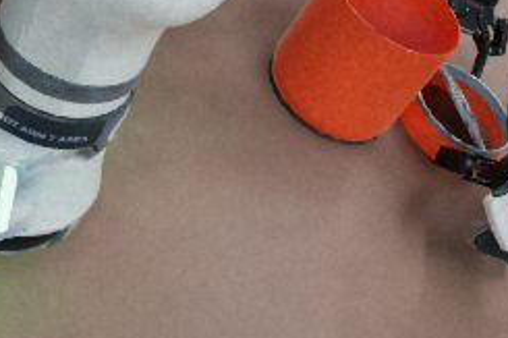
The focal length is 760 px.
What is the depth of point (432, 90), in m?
1.14
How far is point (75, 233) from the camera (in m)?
0.70
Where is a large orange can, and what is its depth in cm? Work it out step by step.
Pixel: (357, 73)
Endpoints: (303, 6), (418, 92)
Span in pixels = √((418 - 303)² + (92 - 6)²) = 144 px
Physical span ≈ 17.4 cm
Depth = focal length × physical span / span in pixels = 760 × 17.4 / 144 = 91.8 cm
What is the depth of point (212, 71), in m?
0.93
